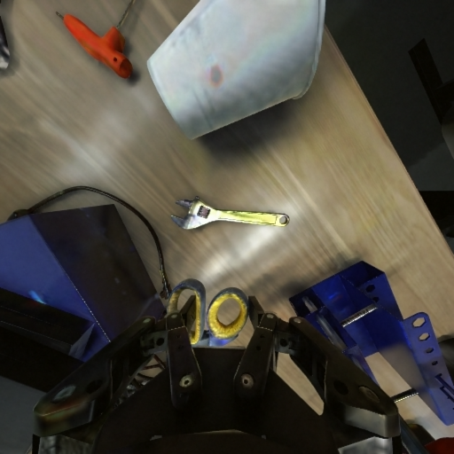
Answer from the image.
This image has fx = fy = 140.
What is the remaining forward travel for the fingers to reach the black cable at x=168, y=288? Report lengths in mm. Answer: Around 44 mm forward.
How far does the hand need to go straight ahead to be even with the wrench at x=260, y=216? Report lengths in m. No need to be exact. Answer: About 0.02 m.
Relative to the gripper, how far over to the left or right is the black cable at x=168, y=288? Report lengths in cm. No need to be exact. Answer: Approximately 8 cm left.
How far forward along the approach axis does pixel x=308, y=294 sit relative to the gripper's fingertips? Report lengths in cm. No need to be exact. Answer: Roughly 6 cm ahead of the tips.
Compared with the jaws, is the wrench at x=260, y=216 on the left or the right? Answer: Should be right.
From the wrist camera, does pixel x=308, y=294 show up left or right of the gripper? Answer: Easy: right.
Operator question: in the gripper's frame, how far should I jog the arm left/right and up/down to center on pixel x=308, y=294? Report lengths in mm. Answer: It's 131 mm right and 18 mm down in the gripper's frame.
